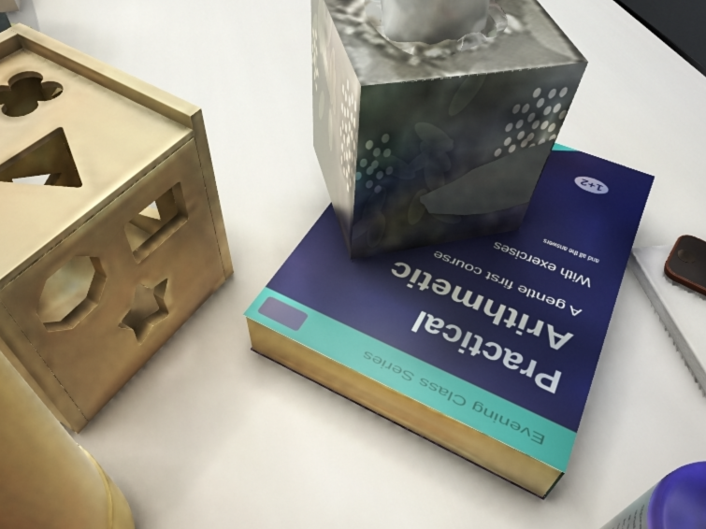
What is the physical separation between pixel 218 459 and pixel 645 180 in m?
0.339

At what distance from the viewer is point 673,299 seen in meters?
0.398

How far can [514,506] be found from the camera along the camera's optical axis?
0.324 metres

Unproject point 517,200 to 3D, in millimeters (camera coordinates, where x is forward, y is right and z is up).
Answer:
(368, 101, 39)

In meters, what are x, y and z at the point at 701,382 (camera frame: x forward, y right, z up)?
(0.369, 0.214, -0.073)

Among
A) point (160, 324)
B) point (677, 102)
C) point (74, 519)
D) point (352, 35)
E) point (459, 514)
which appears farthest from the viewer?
point (677, 102)

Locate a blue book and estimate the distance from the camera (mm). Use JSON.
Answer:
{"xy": [497, 393], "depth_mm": 319}

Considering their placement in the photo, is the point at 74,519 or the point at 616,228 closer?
the point at 74,519

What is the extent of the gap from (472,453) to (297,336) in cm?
11.6

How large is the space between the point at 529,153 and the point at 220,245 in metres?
0.196

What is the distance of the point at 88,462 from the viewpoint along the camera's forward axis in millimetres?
263

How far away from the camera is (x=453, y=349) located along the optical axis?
13.21 inches

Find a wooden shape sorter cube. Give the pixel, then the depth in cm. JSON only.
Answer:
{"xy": [120, 276], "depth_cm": 31.3}

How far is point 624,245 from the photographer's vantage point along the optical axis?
38.6cm

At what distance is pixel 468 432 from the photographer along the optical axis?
1.032 feet

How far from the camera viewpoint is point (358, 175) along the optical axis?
317 millimetres

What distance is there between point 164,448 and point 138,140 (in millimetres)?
169

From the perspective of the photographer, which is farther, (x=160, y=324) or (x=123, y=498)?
(x=160, y=324)

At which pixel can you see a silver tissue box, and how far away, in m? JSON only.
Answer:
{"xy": [464, 128], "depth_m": 0.309}

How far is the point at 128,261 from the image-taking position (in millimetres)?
313
